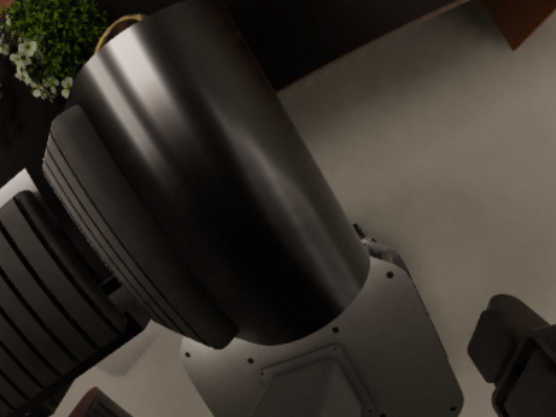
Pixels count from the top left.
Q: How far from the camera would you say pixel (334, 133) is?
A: About 100.9 cm from the camera.
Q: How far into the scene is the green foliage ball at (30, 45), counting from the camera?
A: It's about 24.7 cm away.
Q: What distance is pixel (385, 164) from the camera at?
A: Maybe 97.8 cm.
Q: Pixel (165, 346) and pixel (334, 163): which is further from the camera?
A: That would be pixel (165, 346).
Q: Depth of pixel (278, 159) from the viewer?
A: It's 2.2 cm away.
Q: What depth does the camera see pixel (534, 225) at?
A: Depth: 87.0 cm.
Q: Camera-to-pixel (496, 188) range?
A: The depth is 89.7 cm.
